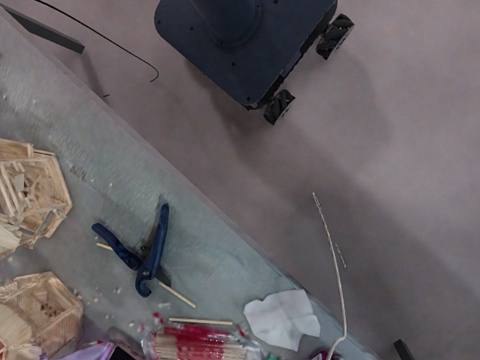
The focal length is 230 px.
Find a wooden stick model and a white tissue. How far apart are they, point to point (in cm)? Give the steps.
Wooden stick model: pixel (41, 189), depth ≈ 47.0 cm
White tissue: pixel (279, 316), depth ≈ 42.5 cm
Difference across the image ≈ 53.0 cm
Depth difference = 47.0 - 42.5 = 4.5 cm
Straight-line distance = sqrt(difference across the image^2 + depth difference^2) = sqrt(53.0^2 + 4.5^2) = 53.2 cm
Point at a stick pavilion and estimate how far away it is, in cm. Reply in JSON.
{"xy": [24, 307], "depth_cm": 55.6}
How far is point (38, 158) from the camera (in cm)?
42.1
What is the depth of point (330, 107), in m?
1.010
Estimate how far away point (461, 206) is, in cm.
99.3
